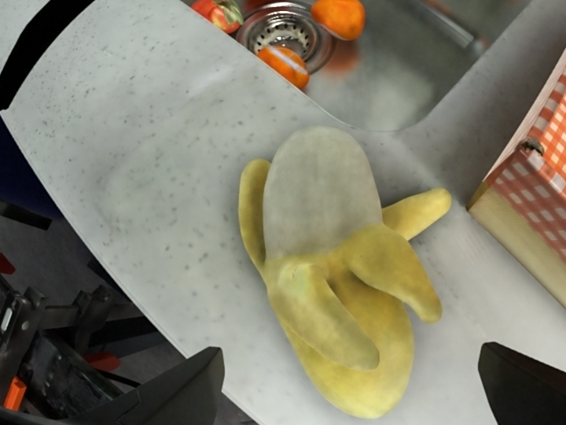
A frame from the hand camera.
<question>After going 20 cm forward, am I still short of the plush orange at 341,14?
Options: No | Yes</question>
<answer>Yes</answer>
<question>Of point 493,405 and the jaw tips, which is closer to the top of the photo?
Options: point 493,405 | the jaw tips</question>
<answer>the jaw tips</answer>
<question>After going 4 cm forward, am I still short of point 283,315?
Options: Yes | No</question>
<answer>No</answer>
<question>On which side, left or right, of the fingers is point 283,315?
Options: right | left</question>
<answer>left</answer>
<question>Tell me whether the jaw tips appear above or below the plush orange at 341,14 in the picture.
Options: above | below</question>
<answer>below</answer>
